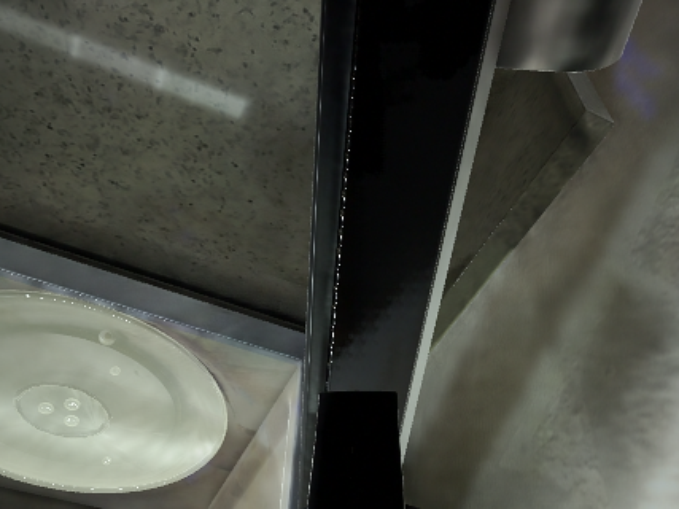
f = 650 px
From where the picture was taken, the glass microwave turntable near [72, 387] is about 53.6 cm away.
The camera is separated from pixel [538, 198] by 35.2 cm.
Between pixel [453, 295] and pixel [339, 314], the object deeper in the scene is pixel [453, 295].
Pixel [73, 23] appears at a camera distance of 40.1 cm.
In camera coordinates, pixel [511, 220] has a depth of 36.2 cm.
